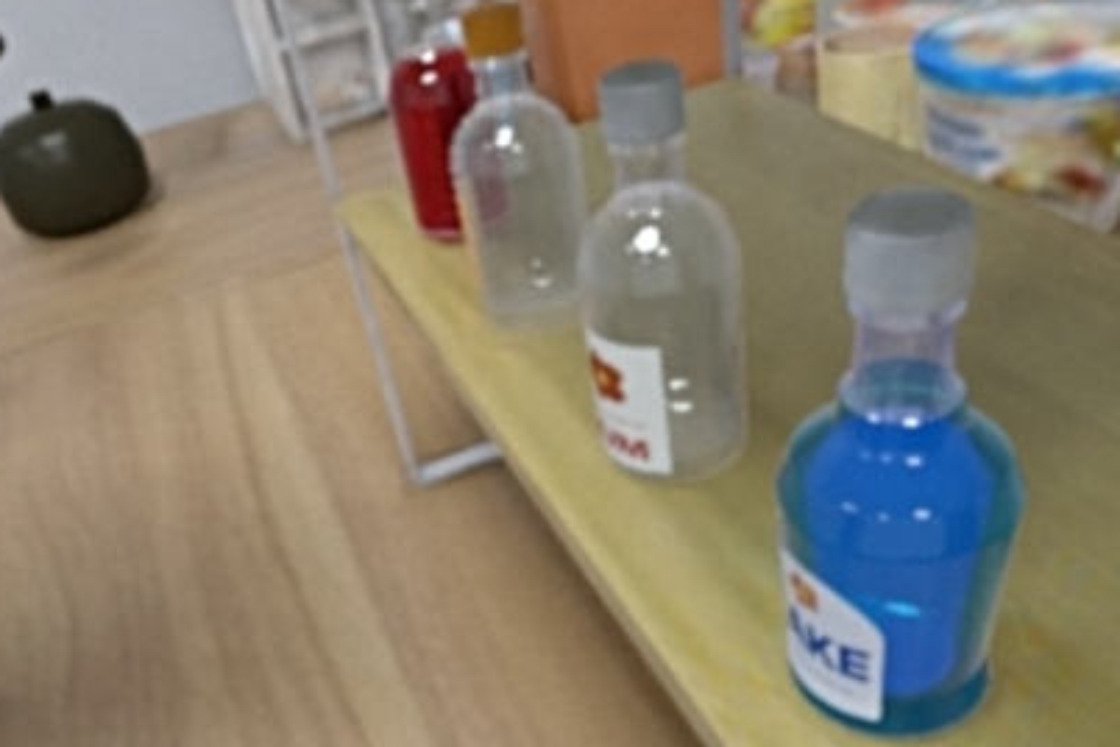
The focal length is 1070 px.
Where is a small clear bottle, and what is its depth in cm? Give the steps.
Position in the image: (695, 425)
Opposite edges: (582, 319), (740, 299)
Size in pixels = √((740 - 582)² + (319 - 299)²) = 159 px
True size ≈ 3.8 cm
Distance = focal length · true size / size in pixels = 1070 · 3.8 / 159 = 25.6 cm
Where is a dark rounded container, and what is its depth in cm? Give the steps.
Position in the image: (62, 196)
Opposite edges: (41, 89), (89, 233)
Size in pixels = √((89 - 41)² + (233 - 89)²) = 152 px
True size ≈ 13.1 cm
Distance = focal length · true size / size in pixels = 1070 · 13.1 / 152 = 92.2 cm
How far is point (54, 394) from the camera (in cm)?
74.7
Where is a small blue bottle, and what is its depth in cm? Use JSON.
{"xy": [906, 472], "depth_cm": 17.6}
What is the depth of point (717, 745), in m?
0.220
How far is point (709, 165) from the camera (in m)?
0.443
